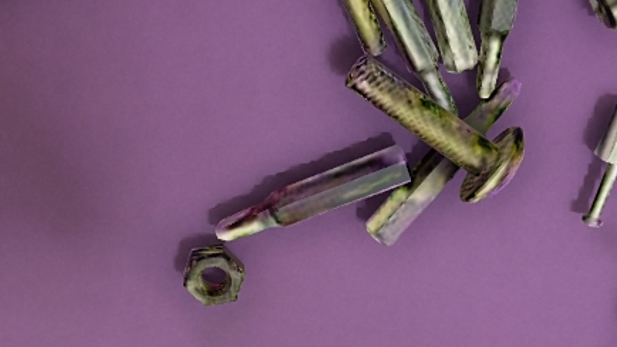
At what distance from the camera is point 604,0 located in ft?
0.47

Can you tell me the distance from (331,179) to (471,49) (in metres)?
0.03

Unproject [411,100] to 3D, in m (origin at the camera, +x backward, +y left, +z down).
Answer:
(-0.142, -0.014, -0.010)

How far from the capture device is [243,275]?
0.502 ft

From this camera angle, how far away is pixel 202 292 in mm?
153

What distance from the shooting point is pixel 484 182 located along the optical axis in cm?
14.2

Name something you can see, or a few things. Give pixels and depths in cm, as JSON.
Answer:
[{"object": "brass screw", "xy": [377, 46], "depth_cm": 14.3}, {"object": "hex nut", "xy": [226, 292], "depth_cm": 15.3}]

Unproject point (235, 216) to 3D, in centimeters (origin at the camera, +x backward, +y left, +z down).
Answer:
(-15.0, 1.1, 0.6)

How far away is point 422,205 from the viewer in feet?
0.50

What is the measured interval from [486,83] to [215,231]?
4.3 centimetres

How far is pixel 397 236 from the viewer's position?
0.501 ft

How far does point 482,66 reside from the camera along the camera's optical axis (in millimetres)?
146

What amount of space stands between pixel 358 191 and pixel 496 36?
0.03m

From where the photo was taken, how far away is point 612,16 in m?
0.14
